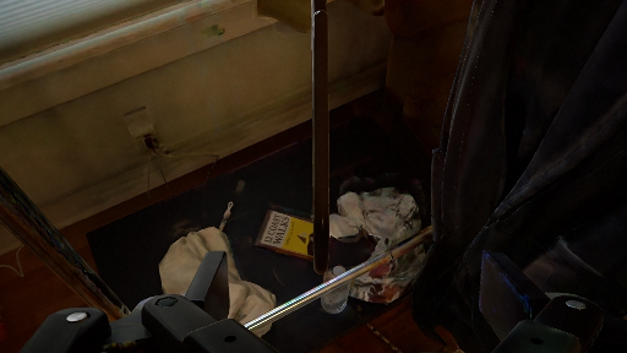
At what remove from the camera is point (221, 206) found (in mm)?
1355

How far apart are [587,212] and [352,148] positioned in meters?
0.949

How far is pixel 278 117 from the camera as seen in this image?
2004 millimetres

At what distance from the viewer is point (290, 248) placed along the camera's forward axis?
4.144ft

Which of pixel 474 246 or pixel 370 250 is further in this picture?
pixel 370 250

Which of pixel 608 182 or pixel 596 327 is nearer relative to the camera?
pixel 596 327

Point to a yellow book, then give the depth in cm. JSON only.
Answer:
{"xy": [282, 228], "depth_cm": 129.5}

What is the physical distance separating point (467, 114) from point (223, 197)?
85.4cm

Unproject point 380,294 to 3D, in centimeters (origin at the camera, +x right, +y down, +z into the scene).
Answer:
(16.2, 28.7, 119.6)

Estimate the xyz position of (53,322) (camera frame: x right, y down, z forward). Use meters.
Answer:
(-0.059, 0.033, 0.112)

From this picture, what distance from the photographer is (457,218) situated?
0.768 m

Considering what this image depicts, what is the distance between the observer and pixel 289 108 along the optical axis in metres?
2.001

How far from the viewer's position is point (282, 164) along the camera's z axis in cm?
143.6

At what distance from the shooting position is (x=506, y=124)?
757 millimetres

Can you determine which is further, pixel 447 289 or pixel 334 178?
pixel 334 178

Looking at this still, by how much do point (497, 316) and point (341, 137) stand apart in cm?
135.4

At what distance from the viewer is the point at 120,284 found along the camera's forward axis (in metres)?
1.226

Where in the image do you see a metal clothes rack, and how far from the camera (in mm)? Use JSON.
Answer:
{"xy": [32, 229], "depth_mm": 353}

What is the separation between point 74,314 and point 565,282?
645 mm
